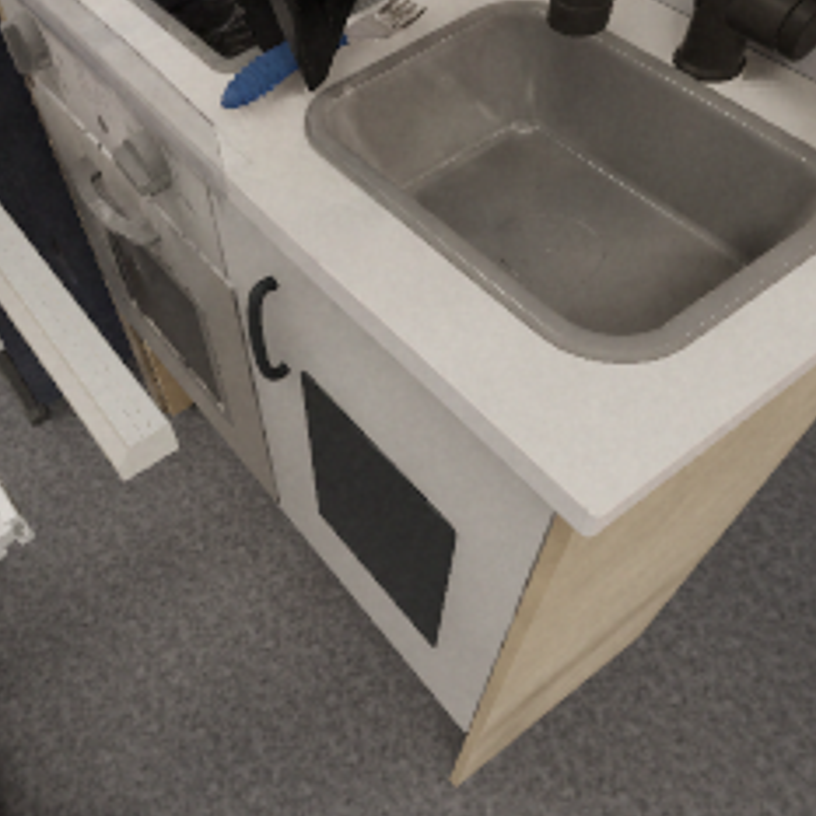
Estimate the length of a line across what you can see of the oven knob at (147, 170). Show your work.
Actual span ≈ 4.1 cm
Edge pixels: (125, 136), (161, 192)
Span in pixels = sqrt((161 - 125)^2 + (192 - 136)^2) = 67 px
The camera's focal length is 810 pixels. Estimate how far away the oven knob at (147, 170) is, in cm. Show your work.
Depth = focal length * actual span / span in pixels = 810 * 4.1 / 67 = 49.6 cm
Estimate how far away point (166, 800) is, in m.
0.873
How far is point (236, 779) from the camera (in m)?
0.879
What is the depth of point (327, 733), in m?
0.896
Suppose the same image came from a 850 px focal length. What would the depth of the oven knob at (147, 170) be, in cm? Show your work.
Depth = focal length * actual span / span in pixels = 850 * 4.1 / 67 = 52.0 cm
